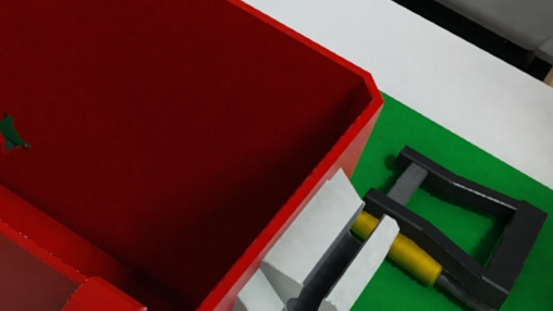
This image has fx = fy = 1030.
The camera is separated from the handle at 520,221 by 44.4 cm.
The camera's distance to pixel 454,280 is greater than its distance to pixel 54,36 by 7.9 cm.
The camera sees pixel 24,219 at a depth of 39.3 cm.
